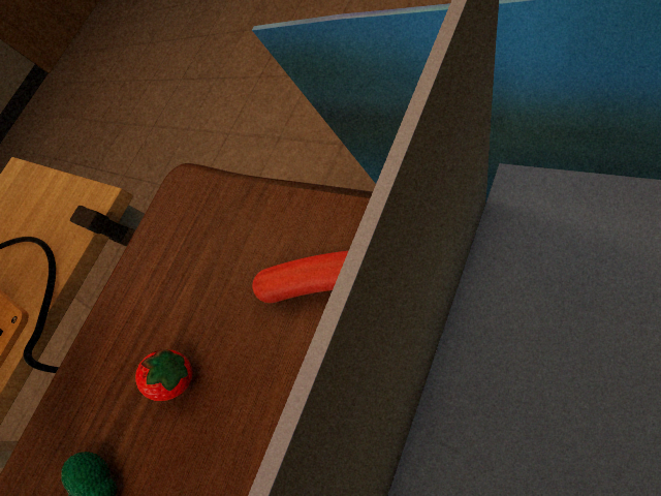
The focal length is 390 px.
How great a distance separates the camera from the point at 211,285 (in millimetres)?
341

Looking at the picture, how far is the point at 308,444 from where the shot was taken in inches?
3.63

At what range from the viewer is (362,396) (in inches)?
4.94

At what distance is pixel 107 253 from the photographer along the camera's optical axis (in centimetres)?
172.3

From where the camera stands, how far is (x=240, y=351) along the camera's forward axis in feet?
0.977

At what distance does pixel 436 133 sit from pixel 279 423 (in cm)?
9.2

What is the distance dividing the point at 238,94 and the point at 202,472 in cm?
172.9

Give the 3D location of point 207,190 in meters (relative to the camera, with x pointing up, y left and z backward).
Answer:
(0.059, 0.127, -0.398)

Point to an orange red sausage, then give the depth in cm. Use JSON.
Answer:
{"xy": [296, 278], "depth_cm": 26.8}

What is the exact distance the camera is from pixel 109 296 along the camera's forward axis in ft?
1.325

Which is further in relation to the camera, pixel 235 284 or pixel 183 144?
pixel 183 144

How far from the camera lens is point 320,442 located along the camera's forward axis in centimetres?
10.0

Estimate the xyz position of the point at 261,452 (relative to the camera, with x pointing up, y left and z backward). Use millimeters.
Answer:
(-136, 46, -257)

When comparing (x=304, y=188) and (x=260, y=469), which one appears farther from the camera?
(x=304, y=188)

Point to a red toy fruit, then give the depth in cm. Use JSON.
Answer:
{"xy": [165, 365], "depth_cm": 28.5}

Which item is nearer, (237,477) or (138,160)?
(237,477)

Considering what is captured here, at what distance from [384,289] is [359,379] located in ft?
0.094

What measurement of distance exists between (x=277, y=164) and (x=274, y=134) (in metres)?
0.156

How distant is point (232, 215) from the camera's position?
364mm
